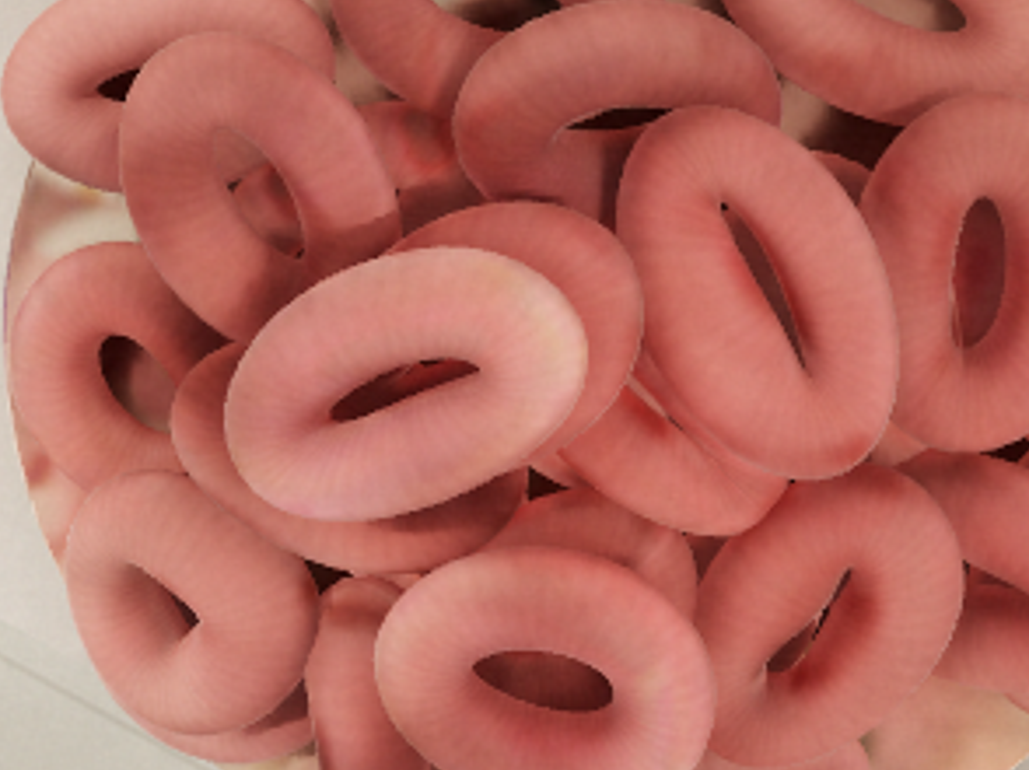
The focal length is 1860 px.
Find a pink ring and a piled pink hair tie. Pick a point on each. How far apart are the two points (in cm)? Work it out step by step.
Pink ring: at (418, 656), depth ≈ 14.1 cm
Piled pink hair tie: at (820, 264), depth ≈ 13.0 cm
Offset across the image ≈ 4.1 cm
Depth offset = 14.1 - 13.0 = 1.1 cm
Distance = √(offset across the image² + depth offset²) = √(4.1² + 1.1²) = 4.2 cm
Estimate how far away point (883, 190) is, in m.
0.13
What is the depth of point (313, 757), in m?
0.17
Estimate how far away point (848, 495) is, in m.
0.14
